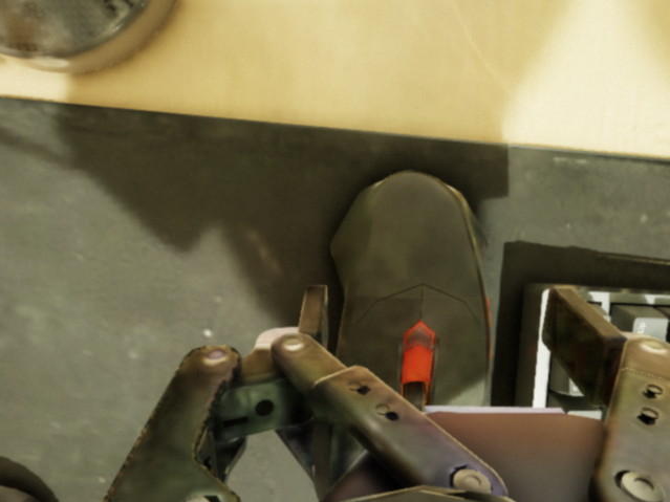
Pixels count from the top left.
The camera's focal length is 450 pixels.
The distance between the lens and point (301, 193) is 0.21 meters.
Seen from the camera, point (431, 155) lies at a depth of 0.21 meters.
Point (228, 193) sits 0.21 meters from the camera.
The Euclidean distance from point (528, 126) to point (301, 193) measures 0.11 meters.
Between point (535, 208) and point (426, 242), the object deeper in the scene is point (535, 208).
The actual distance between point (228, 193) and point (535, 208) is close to 0.14 meters.
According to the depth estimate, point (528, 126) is 0.21 meters from the camera.
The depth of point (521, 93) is 0.21 meters.
